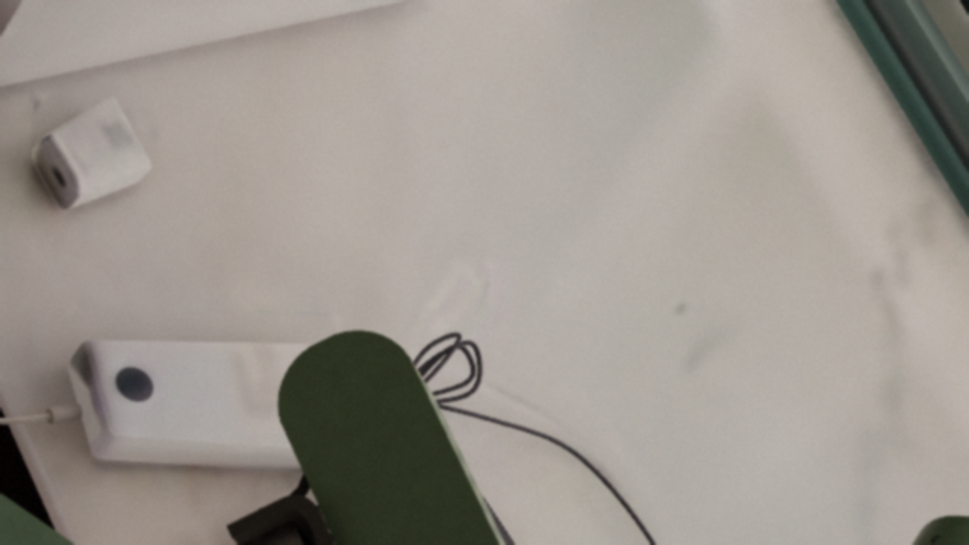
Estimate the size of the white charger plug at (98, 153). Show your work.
Real size ~ 5.9 cm
Endpoints: (46, 183), (134, 133)
Apparent size = sqrt((134 - 46)**2 + (183 - 133)**2) = 101 px
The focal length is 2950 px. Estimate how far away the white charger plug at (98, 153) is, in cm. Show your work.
Distance = focal length * real size / apparent size = 2950 * 5.9 / 101 = 172.3 cm
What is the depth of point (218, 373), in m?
1.571
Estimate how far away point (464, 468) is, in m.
0.850
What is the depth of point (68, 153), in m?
1.612
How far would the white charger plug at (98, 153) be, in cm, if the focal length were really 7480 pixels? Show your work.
Distance = focal length * real size / apparent size = 7480 * 5.9 / 101 = 437.0 cm
